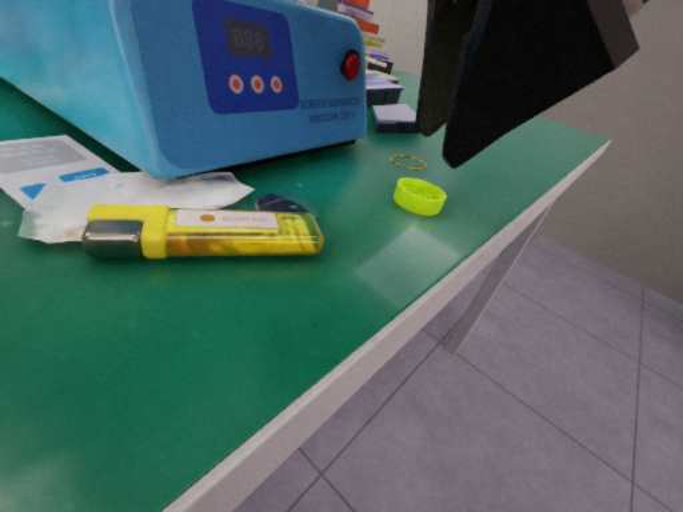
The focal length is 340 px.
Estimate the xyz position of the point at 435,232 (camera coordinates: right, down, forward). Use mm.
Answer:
(53, -13, 191)

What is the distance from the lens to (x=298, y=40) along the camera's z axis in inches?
7.81

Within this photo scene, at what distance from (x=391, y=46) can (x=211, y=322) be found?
996 millimetres

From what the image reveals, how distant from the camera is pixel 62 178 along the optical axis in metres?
0.150

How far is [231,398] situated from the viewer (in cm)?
8.8

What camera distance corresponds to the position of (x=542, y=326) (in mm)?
1372

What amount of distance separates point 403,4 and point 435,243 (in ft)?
3.027

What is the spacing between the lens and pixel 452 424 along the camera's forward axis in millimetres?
924

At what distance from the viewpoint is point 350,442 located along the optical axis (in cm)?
82.5

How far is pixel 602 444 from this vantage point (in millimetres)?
977

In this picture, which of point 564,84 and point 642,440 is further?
point 642,440

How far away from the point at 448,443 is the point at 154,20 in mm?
1011

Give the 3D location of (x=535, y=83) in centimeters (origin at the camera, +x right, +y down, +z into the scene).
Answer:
(8.5, -7.6, 14.7)

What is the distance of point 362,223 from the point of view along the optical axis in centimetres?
18.1

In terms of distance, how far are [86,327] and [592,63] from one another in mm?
206

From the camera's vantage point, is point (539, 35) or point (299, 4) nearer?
point (539, 35)

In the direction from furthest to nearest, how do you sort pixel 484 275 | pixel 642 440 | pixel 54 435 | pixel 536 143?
pixel 484 275 → pixel 642 440 → pixel 536 143 → pixel 54 435
